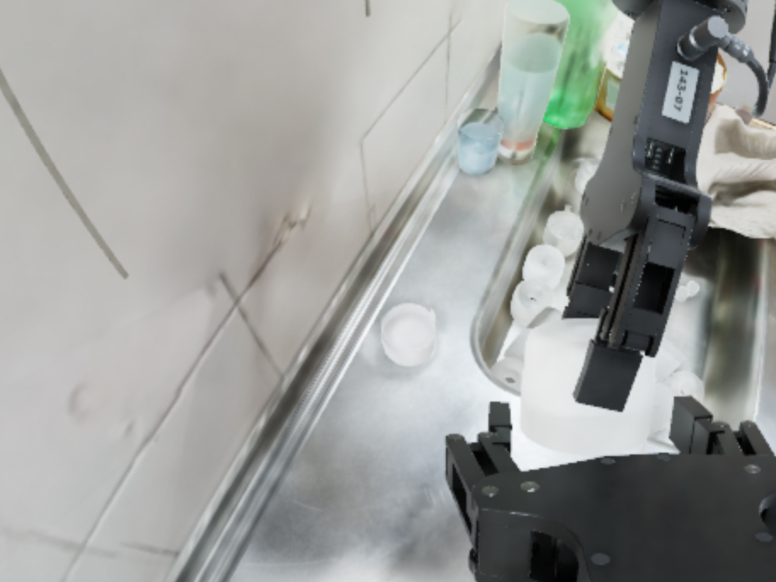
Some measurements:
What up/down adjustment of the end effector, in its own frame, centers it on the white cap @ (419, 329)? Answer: Down by 1.9 in.
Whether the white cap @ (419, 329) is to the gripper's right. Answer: No.
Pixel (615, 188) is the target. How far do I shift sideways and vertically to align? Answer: Right by 0.2 in, then up by 3.4 in.
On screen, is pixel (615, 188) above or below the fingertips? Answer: Above.
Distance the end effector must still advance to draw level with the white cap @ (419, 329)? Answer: 13.1 in.
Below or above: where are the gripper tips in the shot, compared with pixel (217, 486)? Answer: Above.
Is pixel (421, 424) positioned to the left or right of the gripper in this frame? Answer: Left.
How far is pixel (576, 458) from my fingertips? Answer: 13.0 in.
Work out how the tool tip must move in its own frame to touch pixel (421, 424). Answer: Left by 3.8 in, then down by 5.2 in, then forward by 11.5 in.
